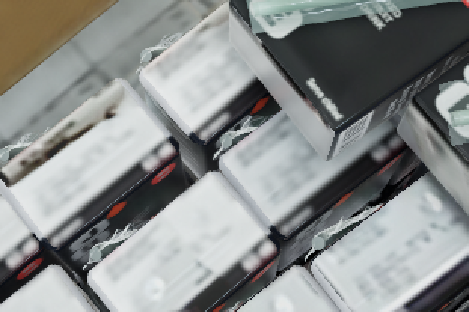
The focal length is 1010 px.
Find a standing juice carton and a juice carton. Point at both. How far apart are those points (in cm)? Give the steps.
Standing juice carton: at (201, 279), depth ~ 28.5 cm
Juice carton: at (368, 55), depth ~ 26.7 cm
Offset in the image plane ~ 7.7 cm
Depth offset = 28.5 - 26.7 = 1.8 cm
Total distance = sqrt(offset in the image plane**2 + depth offset**2) = sqrt(7.7**2 + 1.8**2) = 7.9 cm
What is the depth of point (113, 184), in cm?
29.7
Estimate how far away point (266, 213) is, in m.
0.29
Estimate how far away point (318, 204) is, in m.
0.29
